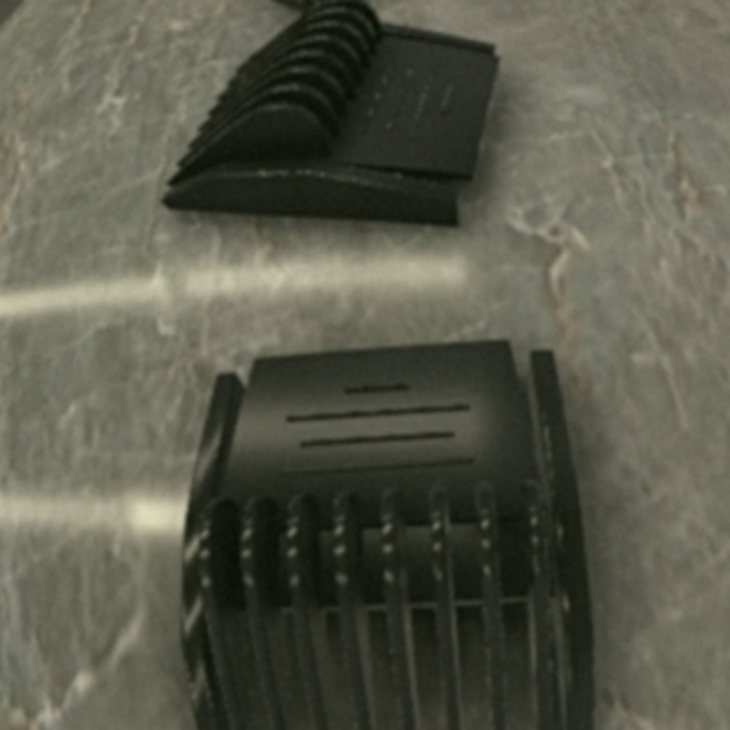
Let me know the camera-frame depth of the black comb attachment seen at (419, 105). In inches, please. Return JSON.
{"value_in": 4.1}
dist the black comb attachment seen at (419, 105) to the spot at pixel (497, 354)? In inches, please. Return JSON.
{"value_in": 2.0}
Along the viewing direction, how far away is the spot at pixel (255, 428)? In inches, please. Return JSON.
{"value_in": 3.1}
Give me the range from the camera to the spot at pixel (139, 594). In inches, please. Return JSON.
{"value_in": 3.1}
